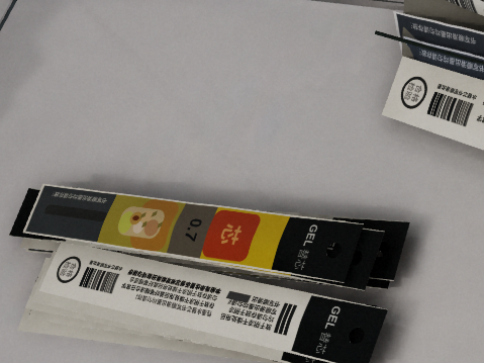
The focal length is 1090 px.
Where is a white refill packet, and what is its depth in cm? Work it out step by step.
Location: (93, 267)
Edges: (206, 332), (219, 274)
Size in the image = sqrt((219 - 206)^2 + (332 - 274)^2) = 59 px
Actual size: about 2.6 cm
Depth = focal length * actual size / size in the image = 1090 * 2.6 / 59 = 48.0 cm
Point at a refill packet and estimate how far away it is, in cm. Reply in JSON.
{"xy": [200, 349], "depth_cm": 46.3}
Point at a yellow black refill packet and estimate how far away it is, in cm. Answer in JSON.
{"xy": [189, 235], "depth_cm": 47.0}
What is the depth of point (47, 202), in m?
0.515
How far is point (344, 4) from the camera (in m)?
0.510
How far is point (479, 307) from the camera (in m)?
0.420
